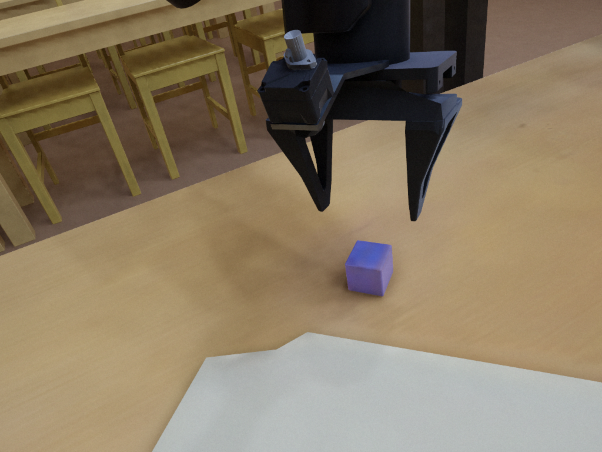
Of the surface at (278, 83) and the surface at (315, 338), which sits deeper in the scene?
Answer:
The surface at (315, 338)
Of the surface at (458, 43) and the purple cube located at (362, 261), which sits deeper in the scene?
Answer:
The surface at (458, 43)
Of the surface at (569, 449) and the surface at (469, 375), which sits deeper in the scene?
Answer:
The surface at (469, 375)
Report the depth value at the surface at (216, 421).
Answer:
Approx. 29.0 centimeters
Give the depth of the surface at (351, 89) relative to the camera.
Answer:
Approx. 27.0 centimeters
